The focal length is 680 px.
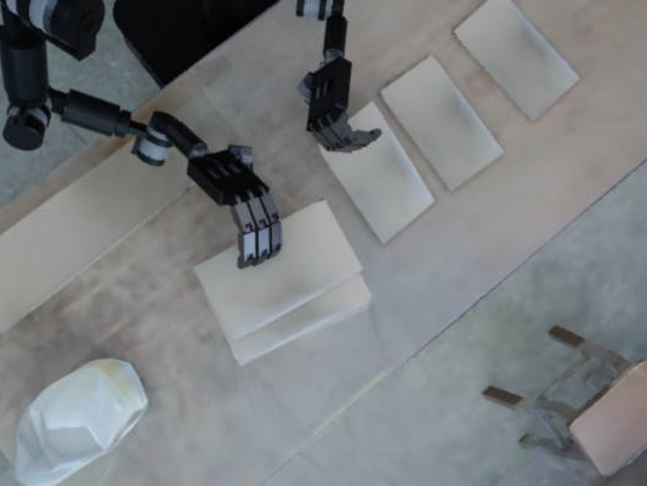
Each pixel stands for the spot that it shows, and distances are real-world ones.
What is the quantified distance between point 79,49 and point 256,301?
59.8 cm

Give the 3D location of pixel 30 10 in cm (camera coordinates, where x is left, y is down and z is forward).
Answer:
(46.3, -36.8, 107.1)

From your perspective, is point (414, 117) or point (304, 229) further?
point (414, 117)

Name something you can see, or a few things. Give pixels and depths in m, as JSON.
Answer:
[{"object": "small wooden stool", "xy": [608, 435], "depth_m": 1.998}, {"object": "white plastic bag", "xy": [55, 453], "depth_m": 1.511}, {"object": "cardboard sheet", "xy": [299, 266], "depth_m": 1.438}]

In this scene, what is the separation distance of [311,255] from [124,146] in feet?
1.88

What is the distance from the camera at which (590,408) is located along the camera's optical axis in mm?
1987

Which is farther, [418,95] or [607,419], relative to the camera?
[607,419]

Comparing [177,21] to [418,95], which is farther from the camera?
[177,21]

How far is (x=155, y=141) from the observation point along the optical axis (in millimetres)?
1479

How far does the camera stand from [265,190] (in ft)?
4.48

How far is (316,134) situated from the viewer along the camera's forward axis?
59.85 inches

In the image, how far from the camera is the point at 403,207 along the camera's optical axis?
1.72m

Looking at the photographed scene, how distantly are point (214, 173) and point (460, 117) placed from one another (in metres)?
0.71

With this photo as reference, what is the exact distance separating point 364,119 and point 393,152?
0.11m

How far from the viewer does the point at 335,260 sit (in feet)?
4.75

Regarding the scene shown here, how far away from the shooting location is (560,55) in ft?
5.94

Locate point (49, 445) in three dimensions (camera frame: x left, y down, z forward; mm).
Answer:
(616, 454, 1519)

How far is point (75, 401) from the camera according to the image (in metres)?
1.41
